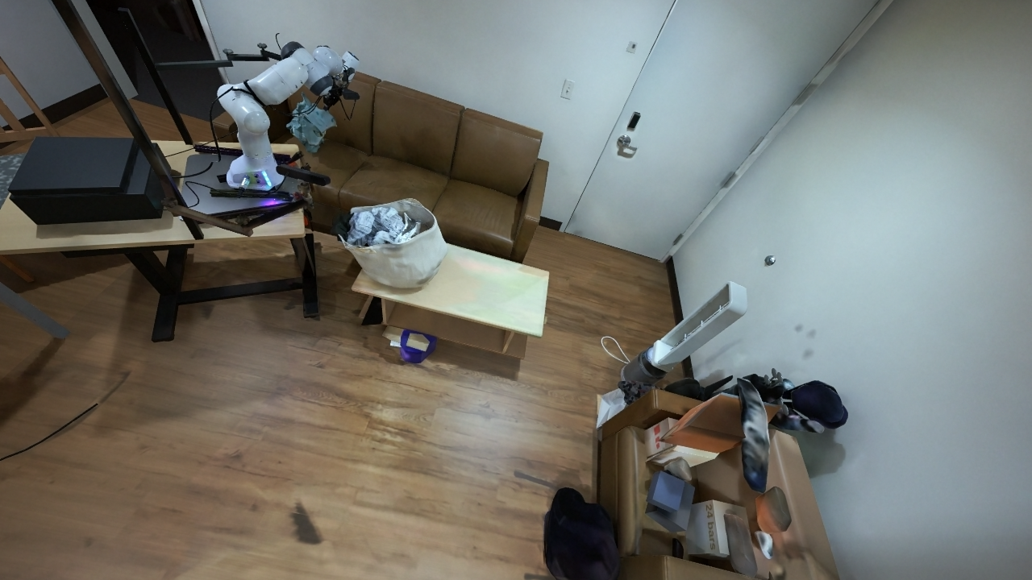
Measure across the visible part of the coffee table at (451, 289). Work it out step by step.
Physical size ≈ 57.7 cm
Opposite edges: (439, 338), (462, 248)
Size in the image = √((462 − 439)² + (338 − 248)²) = 93 px
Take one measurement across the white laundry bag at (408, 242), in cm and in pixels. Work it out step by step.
Physical size ≈ 44.0 cm
Opposite edges: (351, 252), (442, 237)
Size in the image = √((442 − 351)² + (252 − 237)²) = 92 px
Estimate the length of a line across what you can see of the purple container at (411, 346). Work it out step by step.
Physical size ≈ 26.8 cm
Opposite edges: (391, 342), (433, 351)
Size in the image = √((433 − 391)² + (351 − 342)²) = 43 px
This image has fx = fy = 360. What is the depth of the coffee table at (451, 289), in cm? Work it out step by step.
Distance from the camera = focal length × physical size / size in the image = 360 × 57.7 / 93 = 223.4 cm
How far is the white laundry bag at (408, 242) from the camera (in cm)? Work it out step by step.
Distance from the camera = focal length × physical size / size in the image = 360 × 44.0 / 92 = 172.2 cm
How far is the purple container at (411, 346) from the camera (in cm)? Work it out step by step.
Distance from the camera = focal length × physical size / size in the image = 360 × 26.8 / 43 = 224.4 cm
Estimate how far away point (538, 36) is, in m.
2.152
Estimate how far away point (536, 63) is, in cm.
226.2
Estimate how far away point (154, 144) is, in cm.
155.3
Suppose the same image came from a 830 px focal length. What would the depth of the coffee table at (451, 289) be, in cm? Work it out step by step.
Distance from the camera = focal length × physical size / size in the image = 830 × 57.7 / 93 = 515.0 cm
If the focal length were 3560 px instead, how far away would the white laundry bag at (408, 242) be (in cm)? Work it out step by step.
Distance from the camera = focal length × physical size / size in the image = 3560 × 44.0 / 92 = 1702.6 cm
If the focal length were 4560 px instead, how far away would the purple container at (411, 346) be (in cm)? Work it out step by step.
Distance from the camera = focal length × physical size / size in the image = 4560 × 26.8 / 43 = 2842.0 cm
